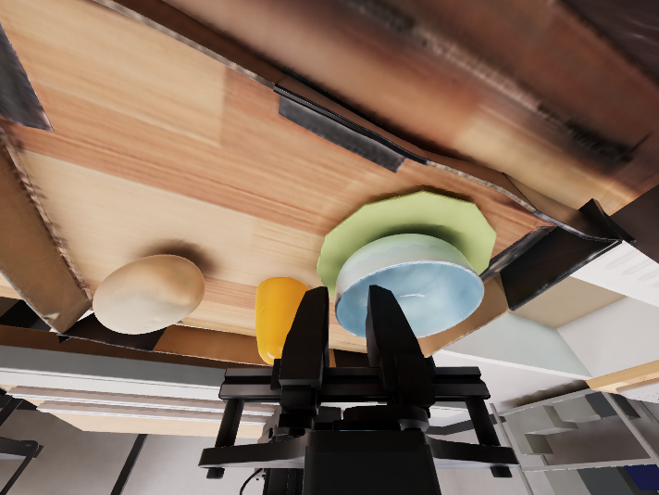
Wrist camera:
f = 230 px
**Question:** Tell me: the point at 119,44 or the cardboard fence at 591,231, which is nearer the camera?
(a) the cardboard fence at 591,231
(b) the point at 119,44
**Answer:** b

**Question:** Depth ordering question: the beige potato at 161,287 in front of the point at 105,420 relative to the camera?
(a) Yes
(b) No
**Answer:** a

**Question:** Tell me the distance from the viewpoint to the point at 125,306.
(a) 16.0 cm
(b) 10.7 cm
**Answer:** b

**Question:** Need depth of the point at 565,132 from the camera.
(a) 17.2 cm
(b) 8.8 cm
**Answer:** b

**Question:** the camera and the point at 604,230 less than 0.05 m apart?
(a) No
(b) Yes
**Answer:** a

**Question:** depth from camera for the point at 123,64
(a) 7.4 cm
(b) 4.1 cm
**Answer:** a

